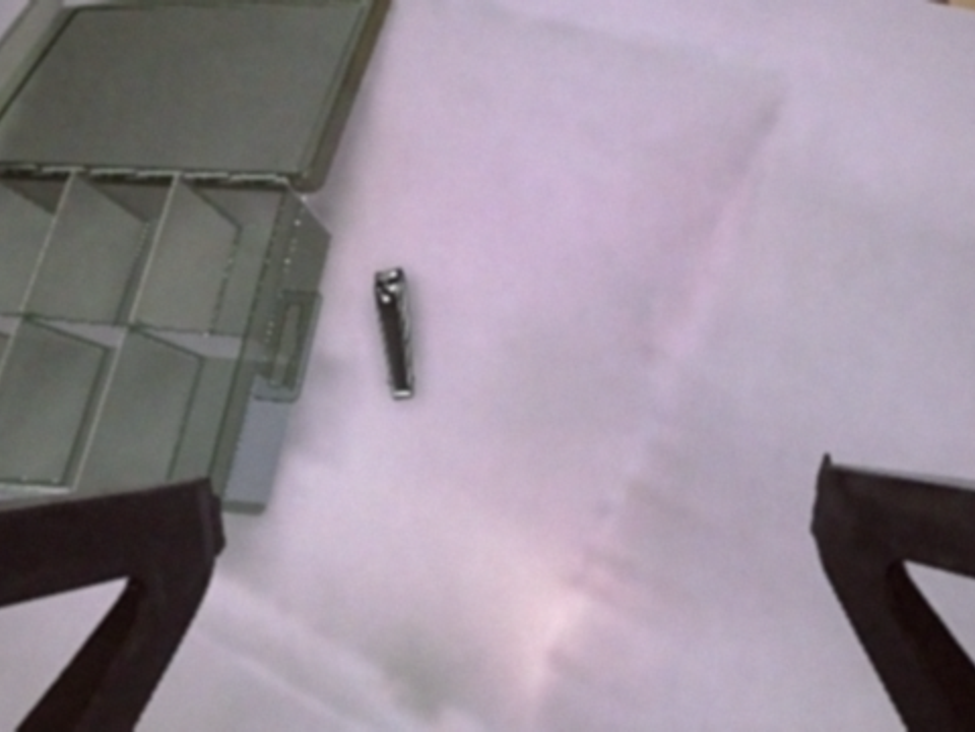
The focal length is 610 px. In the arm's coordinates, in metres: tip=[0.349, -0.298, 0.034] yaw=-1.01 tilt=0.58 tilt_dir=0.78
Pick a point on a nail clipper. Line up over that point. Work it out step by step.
Nail clipper: pixel (391, 306)
Spot straight below the gripper: (576, 527)
Error right in the picture ≈ -0.071 m
Error up in the picture ≈ 0.086 m
Picture right, in the arm's axes = (cos(yaw), sin(yaw)) = (cos(-1.01), sin(-1.01)) = (0.532, -0.847)
Picture up, in the arm's axes = (-sin(yaw), cos(yaw)) = (0.847, 0.532)
Move = error right × picture right + error up × picture up = -0.071 × (0.532, -0.847) + 0.086 × (0.847, 0.532) = (0.035, 0.106) m
Goal = tip + move = (0.349, -0.298) + (0.035, 0.106) = (0.384, -0.192) m
Length of the move = √(0.035² + 0.106²) = 0.112 m
Lined up before moving (within 0.02 m)? 0.112 ≥ 0.02, so no
